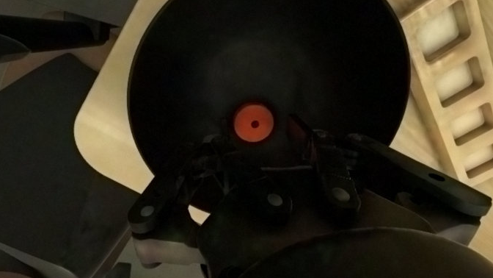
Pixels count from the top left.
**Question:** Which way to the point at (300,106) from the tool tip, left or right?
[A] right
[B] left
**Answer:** [A] right

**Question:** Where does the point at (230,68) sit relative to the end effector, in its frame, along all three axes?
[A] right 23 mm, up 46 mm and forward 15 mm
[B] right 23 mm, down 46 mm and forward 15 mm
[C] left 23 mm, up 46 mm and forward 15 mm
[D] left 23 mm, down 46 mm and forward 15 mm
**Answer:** [C] left 23 mm, up 46 mm and forward 15 mm

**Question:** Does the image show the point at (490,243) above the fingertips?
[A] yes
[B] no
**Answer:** [B] no

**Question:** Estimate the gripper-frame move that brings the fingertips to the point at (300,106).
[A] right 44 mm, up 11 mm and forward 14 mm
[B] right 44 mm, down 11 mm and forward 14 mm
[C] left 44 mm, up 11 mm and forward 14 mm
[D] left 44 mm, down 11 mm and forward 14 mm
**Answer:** [A] right 44 mm, up 11 mm and forward 14 mm

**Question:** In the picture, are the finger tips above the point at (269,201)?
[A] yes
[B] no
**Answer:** [A] yes

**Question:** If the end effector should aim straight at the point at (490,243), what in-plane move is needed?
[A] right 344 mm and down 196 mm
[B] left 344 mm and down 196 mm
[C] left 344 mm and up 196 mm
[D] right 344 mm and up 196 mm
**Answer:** [A] right 344 mm and down 196 mm

